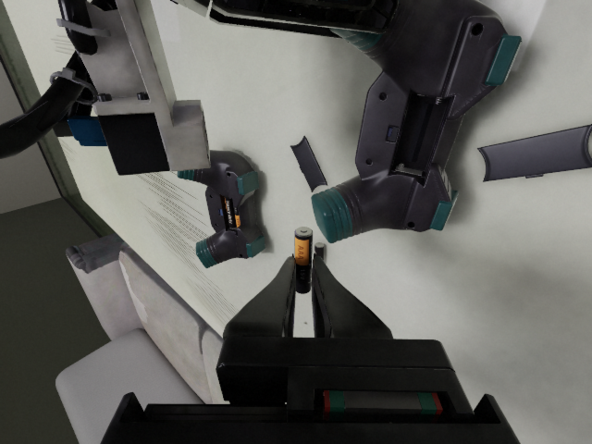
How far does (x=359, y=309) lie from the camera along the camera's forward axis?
0.10 m

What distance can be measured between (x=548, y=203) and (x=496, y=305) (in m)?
0.08

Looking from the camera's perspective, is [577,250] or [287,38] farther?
[287,38]

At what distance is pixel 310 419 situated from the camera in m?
0.07

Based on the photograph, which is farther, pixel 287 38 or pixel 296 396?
pixel 287 38

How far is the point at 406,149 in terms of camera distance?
18.6 centimetres

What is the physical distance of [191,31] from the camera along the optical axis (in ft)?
1.04

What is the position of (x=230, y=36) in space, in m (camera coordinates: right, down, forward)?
(-0.064, -0.183, 0.282)

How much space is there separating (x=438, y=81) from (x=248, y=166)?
21.9cm

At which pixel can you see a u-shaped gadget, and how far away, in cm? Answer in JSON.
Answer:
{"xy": [447, 60], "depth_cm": 14.5}

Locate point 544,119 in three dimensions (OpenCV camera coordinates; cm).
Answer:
(13.4, -5.5, 15.4)

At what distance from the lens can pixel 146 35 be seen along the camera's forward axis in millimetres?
110

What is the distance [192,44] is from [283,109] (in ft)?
0.49

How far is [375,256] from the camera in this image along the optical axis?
0.27 metres

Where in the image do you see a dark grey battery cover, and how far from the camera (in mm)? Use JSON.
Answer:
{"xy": [522, 154], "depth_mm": 164}

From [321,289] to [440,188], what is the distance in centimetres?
10.4

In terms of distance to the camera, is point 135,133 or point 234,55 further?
point 234,55

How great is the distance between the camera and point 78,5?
4.38 inches

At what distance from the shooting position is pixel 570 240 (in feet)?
0.55
